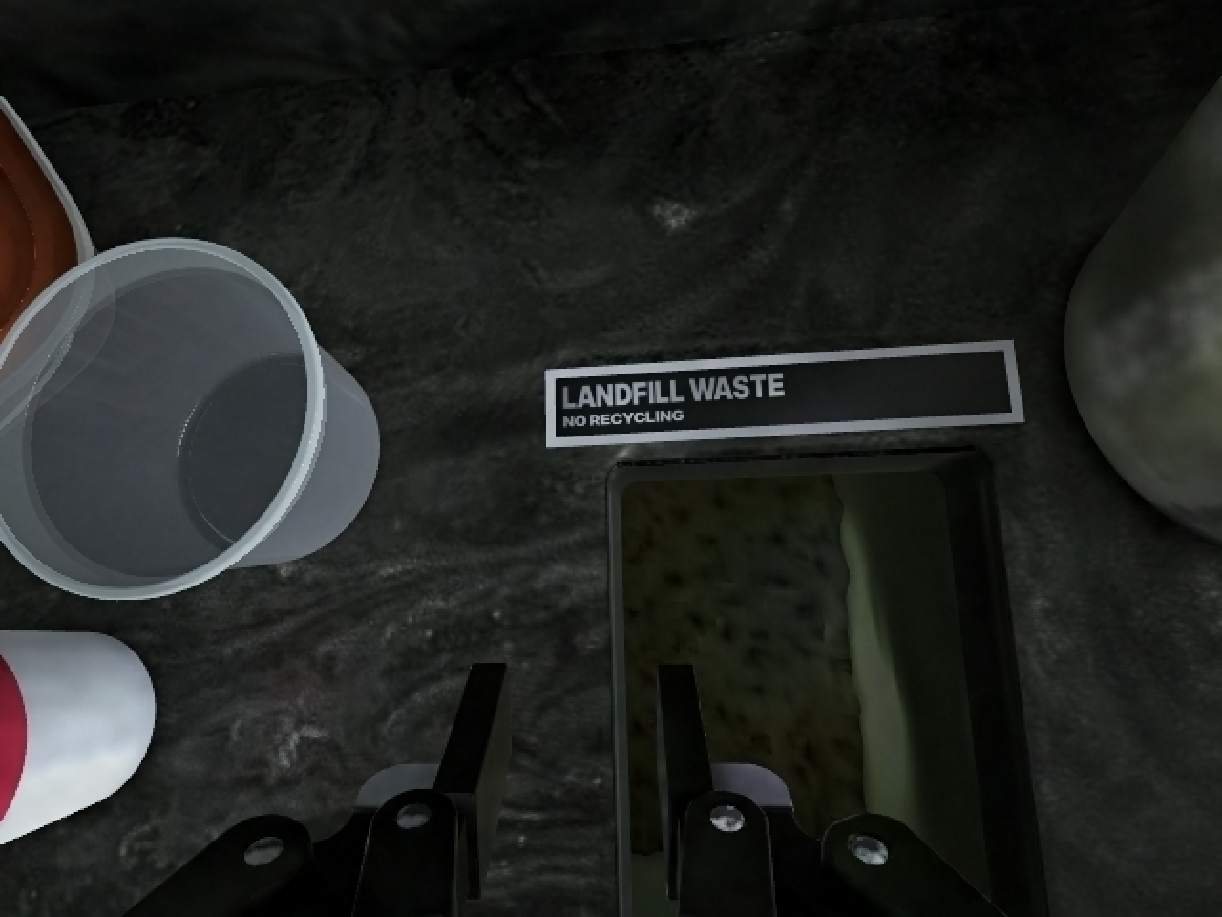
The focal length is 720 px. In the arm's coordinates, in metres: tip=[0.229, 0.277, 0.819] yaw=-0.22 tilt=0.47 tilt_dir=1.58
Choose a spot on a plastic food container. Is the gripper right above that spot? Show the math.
Plastic food container: pixel (81, 230)
Going straight down, the gripper lands at: (675, 611)
Offset right in the picture ≈ -0.213 m
Offset up in the picture ≈ 0.163 m
Picture right, in the arm's axes = (cos(yaw), sin(yaw)) = (cos(-0.22), sin(-0.22)) = (0.976, -0.218)
Picture up, in the arm's axes = (-sin(yaw), cos(yaw)) = (0.218, 0.976)
Move = offset right · picture right + offset up · picture up = -0.213 · (0.976, -0.218) + 0.163 · (0.218, 0.976) = (-0.172, 0.206) m
Goal = tip + move = (0.229, 0.277) + (-0.172, 0.206) = (0.057, 0.483) m
Length of the move = √((-0.172)² + 0.206²) = 0.268 m
Lined up (within 0.02 m)? 0.268 ≥ 0.02, so no
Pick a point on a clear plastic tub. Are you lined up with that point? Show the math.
Clear plastic tub: pixel (167, 472)
Going straight down, the gripper lands at: (675, 611)
Offset right in the picture ≈ -0.192 m
Offset up in the picture ≈ 0.072 m
Picture right, in the arm's axes = (cos(yaw), sin(yaw)) = (cos(-0.22), sin(-0.22)) = (0.976, -0.218)
Picture up, in the arm's axes = (-sin(yaw), cos(yaw)) = (0.218, 0.976)
Move = offset right · picture right + offset up · picture up = -0.192 · (0.976, -0.218) + 0.072 · (0.218, 0.976) = (-0.172, 0.112) m
Goal = tip + move = (0.229, 0.277) + (-0.172, 0.112) = (0.057, 0.389) m
Length of the move = √((-0.172)² + 0.112²) = 0.205 m
Lined up (within 0.02 m)? 0.205 ≥ 0.02, so no
